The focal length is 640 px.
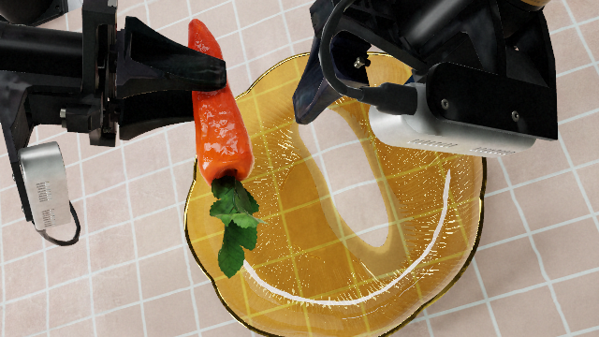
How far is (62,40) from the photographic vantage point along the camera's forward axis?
41.4 cm

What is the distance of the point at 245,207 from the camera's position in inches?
16.62

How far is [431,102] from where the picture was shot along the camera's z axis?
10.69 inches

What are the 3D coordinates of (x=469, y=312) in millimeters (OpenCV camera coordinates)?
(129, 109, 489)

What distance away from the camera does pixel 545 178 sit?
19.88 inches

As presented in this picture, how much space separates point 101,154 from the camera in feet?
2.088

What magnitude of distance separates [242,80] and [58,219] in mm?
239

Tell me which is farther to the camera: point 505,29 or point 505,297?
point 505,297

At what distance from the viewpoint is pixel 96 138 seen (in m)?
0.483

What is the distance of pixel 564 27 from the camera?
0.541 metres

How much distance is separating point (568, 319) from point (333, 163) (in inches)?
8.65

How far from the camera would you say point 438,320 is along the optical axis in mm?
493

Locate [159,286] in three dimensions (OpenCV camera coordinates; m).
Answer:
(-0.124, 0.105, 0.570)

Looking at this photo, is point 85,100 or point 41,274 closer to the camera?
point 85,100

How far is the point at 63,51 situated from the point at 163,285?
24.1cm

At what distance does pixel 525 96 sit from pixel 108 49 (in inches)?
10.18

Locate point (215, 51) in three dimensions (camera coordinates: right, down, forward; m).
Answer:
(-0.060, -0.084, 0.459)

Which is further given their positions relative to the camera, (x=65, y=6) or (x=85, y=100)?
(x=65, y=6)

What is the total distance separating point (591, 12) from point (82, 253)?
500 mm

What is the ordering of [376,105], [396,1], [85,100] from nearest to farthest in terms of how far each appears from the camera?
[376,105], [396,1], [85,100]

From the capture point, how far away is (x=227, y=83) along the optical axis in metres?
0.448

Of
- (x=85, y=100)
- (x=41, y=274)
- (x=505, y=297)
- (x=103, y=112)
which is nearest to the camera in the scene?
(x=85, y=100)

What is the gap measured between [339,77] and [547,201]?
0.245m
